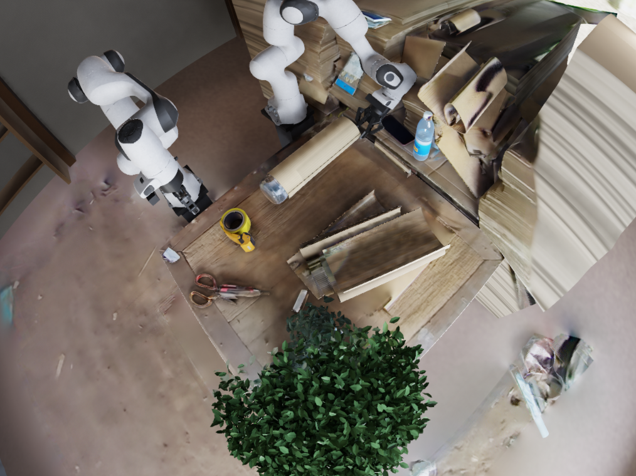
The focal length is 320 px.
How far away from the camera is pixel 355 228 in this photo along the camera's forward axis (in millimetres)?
1105

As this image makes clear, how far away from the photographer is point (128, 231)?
6.873ft

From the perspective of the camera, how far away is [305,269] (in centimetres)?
111.2

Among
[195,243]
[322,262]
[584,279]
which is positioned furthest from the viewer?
[584,279]

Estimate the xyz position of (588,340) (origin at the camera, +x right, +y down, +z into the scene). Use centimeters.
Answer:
(154.4, 58.5, 130.8)

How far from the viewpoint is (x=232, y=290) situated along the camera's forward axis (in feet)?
3.564

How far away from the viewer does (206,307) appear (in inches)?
43.20

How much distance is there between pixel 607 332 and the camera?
129.5 centimetres

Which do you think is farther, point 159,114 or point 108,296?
point 108,296

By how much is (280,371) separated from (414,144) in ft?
2.997

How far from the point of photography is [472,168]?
1067 mm

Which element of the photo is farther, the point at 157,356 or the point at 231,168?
the point at 231,168

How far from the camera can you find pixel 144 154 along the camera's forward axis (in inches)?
25.39

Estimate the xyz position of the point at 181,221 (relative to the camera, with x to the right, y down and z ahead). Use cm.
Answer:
(-93.0, -11.4, 205.0)

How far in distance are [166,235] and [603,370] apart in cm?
291.0

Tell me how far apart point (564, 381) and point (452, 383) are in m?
0.672

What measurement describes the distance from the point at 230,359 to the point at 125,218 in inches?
68.26
